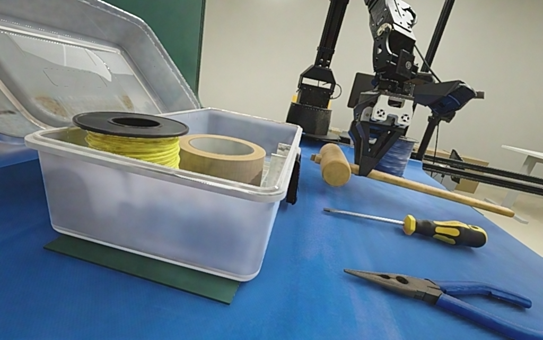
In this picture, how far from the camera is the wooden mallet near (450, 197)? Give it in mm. approx. 365 mm
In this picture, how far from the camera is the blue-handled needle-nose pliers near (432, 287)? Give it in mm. approx. 196 mm
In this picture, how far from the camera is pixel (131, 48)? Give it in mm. approx. 439 mm
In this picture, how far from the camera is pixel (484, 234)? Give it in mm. approx. 276 mm
